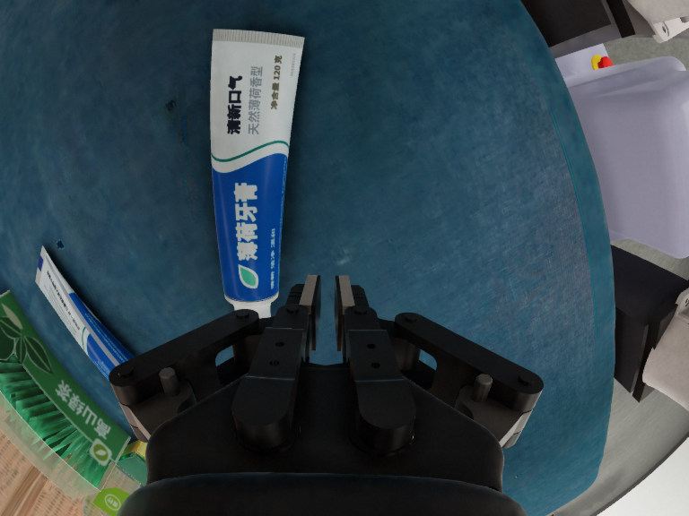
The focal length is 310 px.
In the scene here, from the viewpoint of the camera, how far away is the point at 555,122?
7.30 inches

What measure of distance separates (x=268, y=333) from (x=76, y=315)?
24.5 cm

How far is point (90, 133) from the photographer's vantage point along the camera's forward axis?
0.571 feet

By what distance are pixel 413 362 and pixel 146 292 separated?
218 mm

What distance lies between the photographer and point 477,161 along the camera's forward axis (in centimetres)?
19.6

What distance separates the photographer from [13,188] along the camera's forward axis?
7.03 inches

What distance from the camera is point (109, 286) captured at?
0.706 feet

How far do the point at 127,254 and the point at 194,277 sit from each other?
64 millimetres

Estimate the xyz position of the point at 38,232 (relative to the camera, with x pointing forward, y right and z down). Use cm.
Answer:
(19.5, -29.9, -2.5)

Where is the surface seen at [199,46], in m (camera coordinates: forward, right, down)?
(0.162, -0.100, -0.147)

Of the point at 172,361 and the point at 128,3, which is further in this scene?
the point at 128,3

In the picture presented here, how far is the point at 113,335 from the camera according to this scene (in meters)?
0.231

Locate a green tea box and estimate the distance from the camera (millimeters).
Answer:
[38,414], 180 millimeters

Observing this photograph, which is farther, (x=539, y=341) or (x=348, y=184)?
(x=539, y=341)

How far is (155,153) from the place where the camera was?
185 mm

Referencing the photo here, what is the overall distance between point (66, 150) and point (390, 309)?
30.5 centimetres

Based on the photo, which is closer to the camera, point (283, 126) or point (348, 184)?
point (283, 126)

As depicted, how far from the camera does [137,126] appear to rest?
17.7 cm

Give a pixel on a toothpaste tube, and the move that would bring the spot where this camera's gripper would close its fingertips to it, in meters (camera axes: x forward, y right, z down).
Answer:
(238,78), offset (-0.001, -0.053, -0.125)
